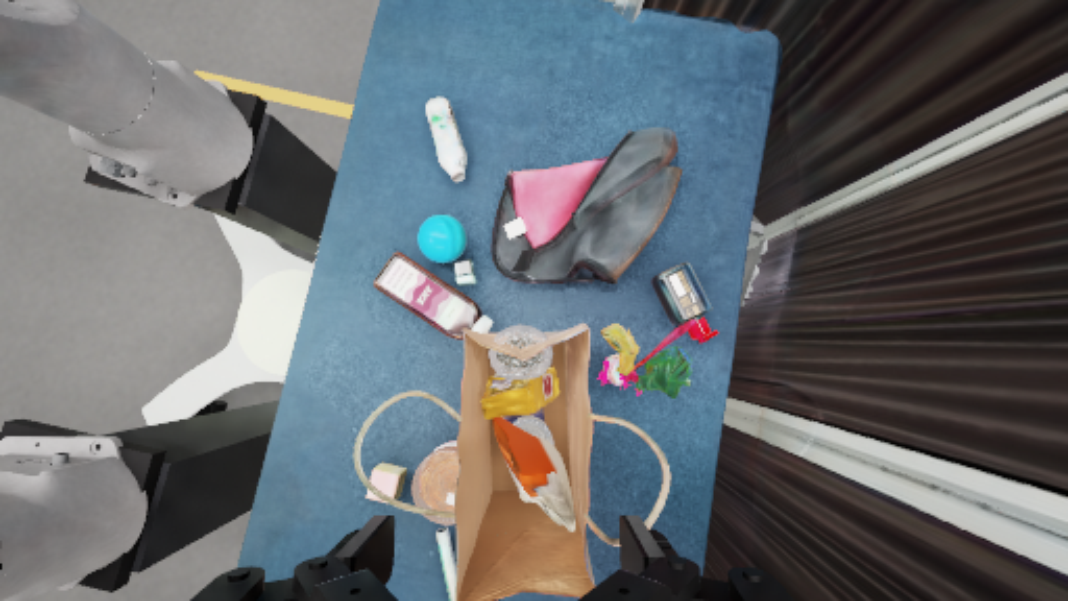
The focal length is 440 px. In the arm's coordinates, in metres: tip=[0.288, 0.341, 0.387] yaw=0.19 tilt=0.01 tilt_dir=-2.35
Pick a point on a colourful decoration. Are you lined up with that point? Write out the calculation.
Colourful decoration: at (670, 364)
Where the gripper would land: (529, 403)
Error right in the picture ≈ 0.151 m
Error up in the picture ≈ 0.056 m
Picture right, in the arm's axes = (cos(yaw), sin(yaw)) = (cos(0.19), sin(0.19)) = (0.982, 0.189)
Picture up, in the arm's axes = (-sin(yaw), cos(yaw)) = (-0.189, 0.982)
Move = error right × picture right + error up × picture up = 0.151 × (0.982, 0.189) + 0.056 × (-0.189, 0.982) = (0.138, 0.084) m
Target = tip + move = (0.288, 0.341) + (0.138, 0.084) = (0.426, 0.425) m
Distance to move = √(0.138² + 0.084²) = 0.162 m
Lined up (within 0.02 m)? 0.162 ≥ 0.02, so no
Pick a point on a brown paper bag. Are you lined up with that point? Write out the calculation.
Brown paper bag: at (532, 562)
Where the gripper would land: (529, 403)
Error right in the picture ≈ 0.008 m
Error up in the picture ≈ -0.102 m
Picture right, in the arm's axes = (cos(yaw), sin(yaw)) = (cos(0.19), sin(0.19)) = (0.982, 0.189)
Picture up, in the arm's axes = (-sin(yaw), cos(yaw)) = (-0.189, 0.982)
Move = error right × picture right + error up × picture up = 0.008 × (0.982, 0.189) + (-0.102) × (-0.189, 0.982) = (0.027, -0.099) m
Target = tip + move = (0.288, 0.341) + (0.027, -0.099) = (0.315, 0.242) m
Distance to move = √(0.027² + (-0.099)²) = 0.103 m
Lined up (within 0.02 m)? 0.103 ≥ 0.02, so no
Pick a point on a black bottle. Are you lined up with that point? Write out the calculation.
Black bottle: at (678, 309)
Where the gripper would land: (529, 403)
Error right in the picture ≈ 0.193 m
Error up in the picture ≈ 0.122 m
Picture right, in the arm's axes = (cos(yaw), sin(yaw)) = (cos(0.19), sin(0.19)) = (0.982, 0.189)
Picture up, in the arm's axes = (-sin(yaw), cos(yaw)) = (-0.189, 0.982)
Move = error right × picture right + error up × picture up = 0.193 × (0.982, 0.189) + 0.122 × (-0.189, 0.982) = (0.166, 0.156) m
Target = tip + move = (0.288, 0.341) + (0.166, 0.156) = (0.454, 0.497) m
Distance to move = √(0.166² + 0.156²) = 0.228 m
Lined up (within 0.02 m)? 0.228 ≥ 0.02, so no
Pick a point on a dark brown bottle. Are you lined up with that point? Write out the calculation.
Dark brown bottle: at (424, 286)
Where the gripper would land: (529, 403)
Error right in the picture ≈ -0.132 m
Error up in the picture ≈ 0.152 m
Picture right, in the arm's axes = (cos(yaw), sin(yaw)) = (cos(0.19), sin(0.19)) = (0.982, 0.189)
Picture up, in the arm's axes = (-sin(yaw), cos(yaw)) = (-0.189, 0.982)
Move = error right × picture right + error up × picture up = -0.132 × (0.982, 0.189) + 0.152 × (-0.189, 0.982) = (-0.158, 0.124) m
Target = tip + move = (0.288, 0.341) + (-0.158, 0.124) = (0.130, 0.465) m
Distance to move = √((-0.158)² + 0.124²) = 0.201 m
Lined up (within 0.02 m)? 0.201 ≥ 0.02, so no
